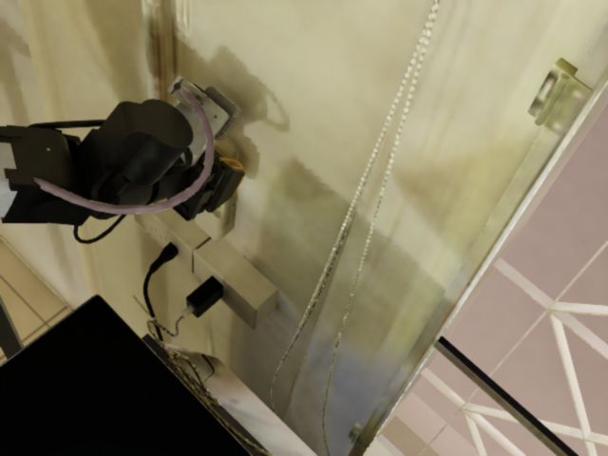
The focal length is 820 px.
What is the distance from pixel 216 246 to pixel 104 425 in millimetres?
517

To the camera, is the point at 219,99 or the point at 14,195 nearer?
the point at 14,195

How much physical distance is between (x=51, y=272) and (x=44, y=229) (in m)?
0.28

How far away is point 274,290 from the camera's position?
109.7cm

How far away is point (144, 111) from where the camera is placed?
733mm

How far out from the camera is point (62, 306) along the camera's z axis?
2.39m

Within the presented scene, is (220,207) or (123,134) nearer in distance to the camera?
(123,134)

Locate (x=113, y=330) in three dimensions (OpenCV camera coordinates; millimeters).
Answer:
(-154, 82, 660)

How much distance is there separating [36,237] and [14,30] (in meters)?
0.91

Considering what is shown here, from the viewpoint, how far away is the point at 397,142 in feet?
2.03

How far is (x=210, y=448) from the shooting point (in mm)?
623

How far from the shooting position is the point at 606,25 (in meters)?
0.48

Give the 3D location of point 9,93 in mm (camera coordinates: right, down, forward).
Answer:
(-550, -252, 1533)

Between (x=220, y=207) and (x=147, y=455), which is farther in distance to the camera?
(x=220, y=207)

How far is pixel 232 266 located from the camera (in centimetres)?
110.8

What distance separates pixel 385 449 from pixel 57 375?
2.564 ft

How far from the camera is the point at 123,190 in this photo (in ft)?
2.52
